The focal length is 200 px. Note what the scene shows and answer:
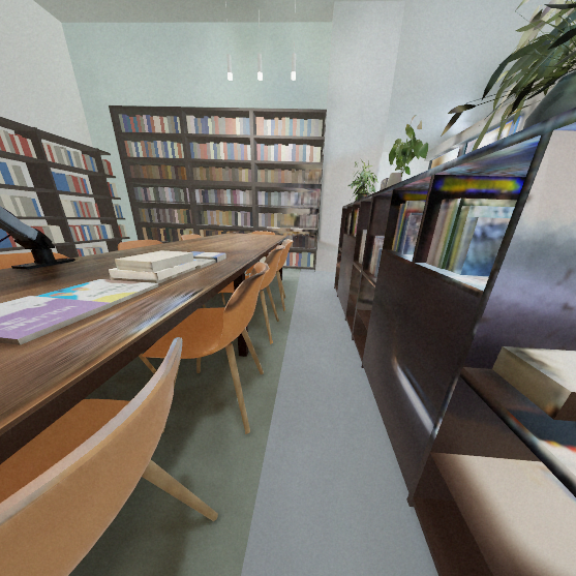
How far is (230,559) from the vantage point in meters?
0.599

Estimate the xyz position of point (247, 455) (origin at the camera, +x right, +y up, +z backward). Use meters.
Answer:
(-0.185, -0.757, -0.875)

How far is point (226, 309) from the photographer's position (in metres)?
0.739

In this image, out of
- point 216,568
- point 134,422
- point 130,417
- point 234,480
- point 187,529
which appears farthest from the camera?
point 234,480

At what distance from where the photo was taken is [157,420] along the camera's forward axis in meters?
0.383

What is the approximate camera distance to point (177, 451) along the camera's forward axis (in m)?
0.893

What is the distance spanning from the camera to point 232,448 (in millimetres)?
904

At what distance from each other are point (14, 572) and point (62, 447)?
0.421m

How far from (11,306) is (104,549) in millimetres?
785

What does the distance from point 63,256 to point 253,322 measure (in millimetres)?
1351

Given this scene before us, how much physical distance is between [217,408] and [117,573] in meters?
0.549

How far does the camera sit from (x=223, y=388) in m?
1.231

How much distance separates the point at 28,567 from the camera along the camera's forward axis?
21.5 centimetres

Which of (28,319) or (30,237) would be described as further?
(30,237)

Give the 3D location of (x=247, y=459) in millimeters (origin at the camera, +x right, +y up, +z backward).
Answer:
(-182, -762, -859)

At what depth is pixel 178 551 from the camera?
0.618 m

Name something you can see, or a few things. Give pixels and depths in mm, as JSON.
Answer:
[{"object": "chair", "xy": [224, 329], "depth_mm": 783}]

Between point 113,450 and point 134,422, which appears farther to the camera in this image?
point 134,422
